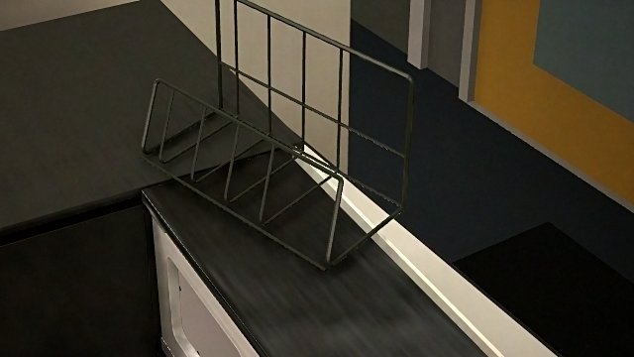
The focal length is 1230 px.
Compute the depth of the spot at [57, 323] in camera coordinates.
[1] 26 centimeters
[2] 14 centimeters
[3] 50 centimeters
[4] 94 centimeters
[4]
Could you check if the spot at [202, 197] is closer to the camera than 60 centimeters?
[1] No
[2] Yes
[1]
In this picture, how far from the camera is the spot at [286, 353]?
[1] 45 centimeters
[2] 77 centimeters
[2]
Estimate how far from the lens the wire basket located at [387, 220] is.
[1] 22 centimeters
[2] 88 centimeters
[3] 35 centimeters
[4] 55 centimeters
[2]
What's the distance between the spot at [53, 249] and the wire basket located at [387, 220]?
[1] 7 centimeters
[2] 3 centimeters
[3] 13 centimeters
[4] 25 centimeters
[4]
